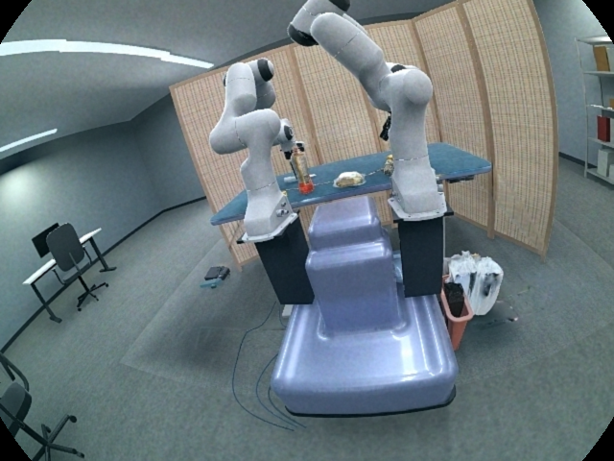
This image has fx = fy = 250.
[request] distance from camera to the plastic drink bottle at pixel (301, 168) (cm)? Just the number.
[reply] 105.5
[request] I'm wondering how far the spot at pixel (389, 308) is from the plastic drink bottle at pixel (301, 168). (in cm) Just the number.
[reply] 67.8
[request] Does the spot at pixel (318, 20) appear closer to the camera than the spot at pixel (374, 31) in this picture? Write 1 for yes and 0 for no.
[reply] 1
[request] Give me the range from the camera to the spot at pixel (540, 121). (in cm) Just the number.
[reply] 82.4
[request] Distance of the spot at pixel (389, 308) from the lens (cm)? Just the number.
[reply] 69.3
